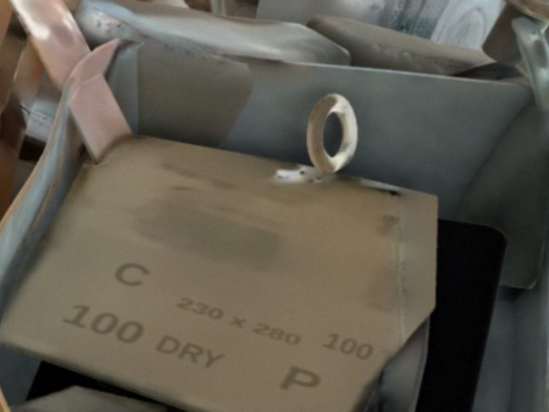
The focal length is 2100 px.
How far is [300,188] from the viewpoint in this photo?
2.586 ft

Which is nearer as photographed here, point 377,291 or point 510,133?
point 377,291

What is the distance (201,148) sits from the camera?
801 mm

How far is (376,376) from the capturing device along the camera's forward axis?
70.1cm

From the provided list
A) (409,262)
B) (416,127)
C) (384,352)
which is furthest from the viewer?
(416,127)

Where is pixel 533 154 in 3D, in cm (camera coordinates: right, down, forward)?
(9.8, -2.0, 79.6)

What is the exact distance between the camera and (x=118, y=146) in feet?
2.594

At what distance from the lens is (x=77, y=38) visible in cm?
79.3

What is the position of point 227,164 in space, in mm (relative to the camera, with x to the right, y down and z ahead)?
(-18, -16, 795)

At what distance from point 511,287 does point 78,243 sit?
200mm

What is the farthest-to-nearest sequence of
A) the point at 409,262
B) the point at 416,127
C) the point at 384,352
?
the point at 416,127 > the point at 409,262 > the point at 384,352

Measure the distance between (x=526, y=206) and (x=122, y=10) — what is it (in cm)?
17.3

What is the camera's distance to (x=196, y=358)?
2.282 feet

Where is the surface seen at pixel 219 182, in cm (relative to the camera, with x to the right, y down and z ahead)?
(-2.0, -0.9, 78.4)

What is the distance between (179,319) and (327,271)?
2.50 inches

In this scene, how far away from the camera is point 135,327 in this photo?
2.311 ft

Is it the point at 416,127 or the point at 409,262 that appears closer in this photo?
the point at 409,262

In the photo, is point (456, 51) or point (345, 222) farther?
point (456, 51)

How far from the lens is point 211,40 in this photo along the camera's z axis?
799 mm

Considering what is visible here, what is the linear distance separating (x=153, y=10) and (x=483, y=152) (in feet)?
0.454

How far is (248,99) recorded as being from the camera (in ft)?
2.655

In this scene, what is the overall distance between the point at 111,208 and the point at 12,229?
0.176 ft

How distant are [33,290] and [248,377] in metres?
0.081
